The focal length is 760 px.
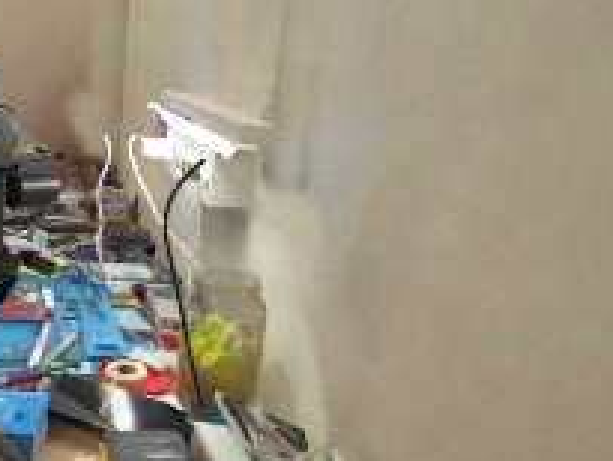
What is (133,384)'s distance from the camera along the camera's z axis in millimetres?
930

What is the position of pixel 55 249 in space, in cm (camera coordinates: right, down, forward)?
(-50.0, 4.0, 144.5)

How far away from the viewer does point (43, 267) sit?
0.973 meters

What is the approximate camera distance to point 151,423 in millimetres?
828

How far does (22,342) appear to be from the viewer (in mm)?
1023

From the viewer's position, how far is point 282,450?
0.758 meters

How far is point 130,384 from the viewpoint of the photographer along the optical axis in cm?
92.8

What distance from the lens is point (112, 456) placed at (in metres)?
0.717

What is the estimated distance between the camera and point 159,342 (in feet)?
3.512

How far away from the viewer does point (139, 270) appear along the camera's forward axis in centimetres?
132.4
